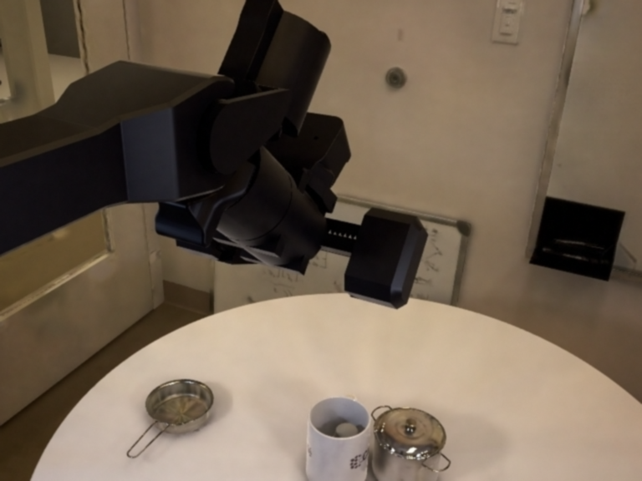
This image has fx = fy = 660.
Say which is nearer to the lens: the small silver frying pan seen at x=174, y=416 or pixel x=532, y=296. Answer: small silver frying pan seen at x=174, y=416
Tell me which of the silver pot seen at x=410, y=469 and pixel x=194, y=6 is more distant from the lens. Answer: pixel x=194, y=6
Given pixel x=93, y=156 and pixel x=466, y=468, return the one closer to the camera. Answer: pixel x=93, y=156
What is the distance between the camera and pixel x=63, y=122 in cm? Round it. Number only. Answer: 27
